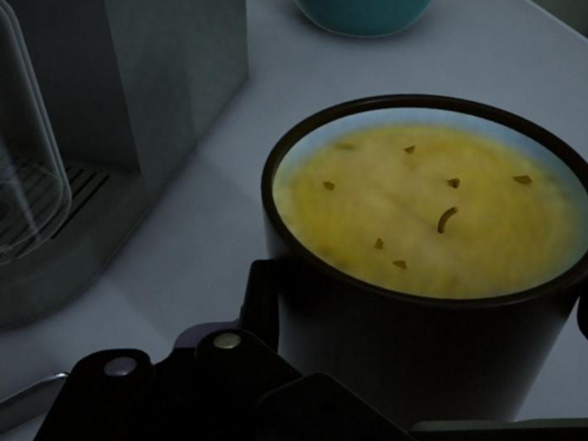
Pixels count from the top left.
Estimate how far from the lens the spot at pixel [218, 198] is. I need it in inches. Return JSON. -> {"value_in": 13.8}
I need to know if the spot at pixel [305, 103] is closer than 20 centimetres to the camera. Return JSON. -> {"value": false}
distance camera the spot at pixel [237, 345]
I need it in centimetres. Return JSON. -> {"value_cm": 10.9}
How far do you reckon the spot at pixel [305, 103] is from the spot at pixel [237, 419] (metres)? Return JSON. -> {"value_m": 0.337}
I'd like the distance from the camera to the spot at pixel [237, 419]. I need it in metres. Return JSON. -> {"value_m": 0.111}
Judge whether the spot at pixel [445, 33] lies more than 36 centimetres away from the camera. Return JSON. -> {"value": true}
